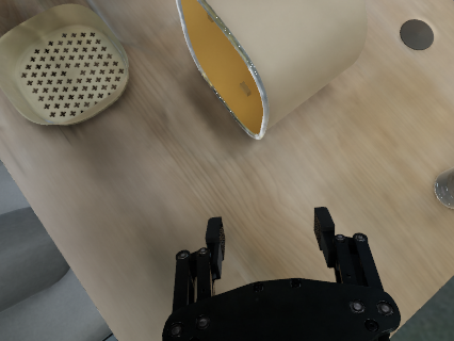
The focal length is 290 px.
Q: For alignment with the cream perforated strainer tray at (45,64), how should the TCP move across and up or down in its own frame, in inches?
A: 9.9 inches left, then 2.3 inches up
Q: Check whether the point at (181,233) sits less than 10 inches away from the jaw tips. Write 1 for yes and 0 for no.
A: 1
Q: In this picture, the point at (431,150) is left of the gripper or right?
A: Right
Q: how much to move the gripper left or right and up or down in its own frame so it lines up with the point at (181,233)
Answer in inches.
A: 3.4 inches left, then 4.1 inches down
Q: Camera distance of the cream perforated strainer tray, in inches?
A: Roughly 13.7 inches
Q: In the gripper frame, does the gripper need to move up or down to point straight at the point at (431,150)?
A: Down
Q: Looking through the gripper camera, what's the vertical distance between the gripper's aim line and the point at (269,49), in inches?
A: 3.5 inches up
